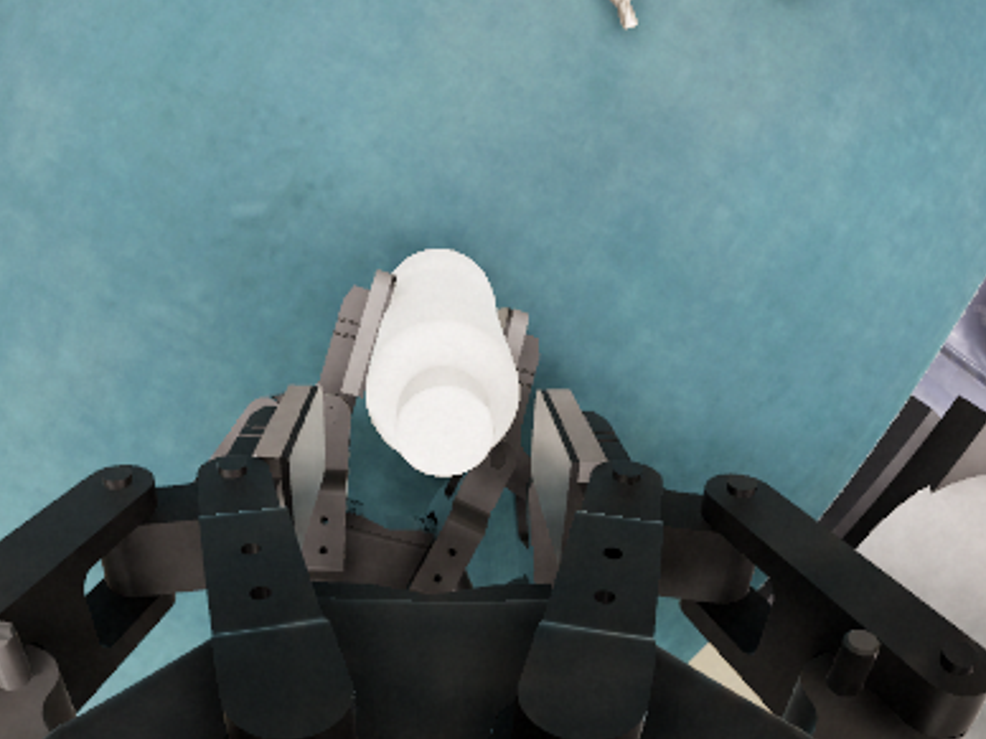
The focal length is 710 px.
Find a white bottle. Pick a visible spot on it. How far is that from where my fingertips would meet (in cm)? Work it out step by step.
Where the fingertips would meet: pixel (428, 436), depth ≈ 15.1 cm
White bottle: pixel (458, 326), depth ≈ 16.3 cm
Ahead = object depth − fingertip depth = 16.3 − 15.1 = 1.2 cm
Right of the fingertips ≈ 0.7 cm
Down from the fingertips ≈ -2.4 cm
Total distance = √(ahead² + right² + down²) = √(1.2² + 0.7² + (-2.4)²) = 2.8 cm
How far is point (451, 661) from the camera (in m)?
0.071
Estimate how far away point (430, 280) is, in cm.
20.5
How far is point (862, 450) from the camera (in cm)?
29.3
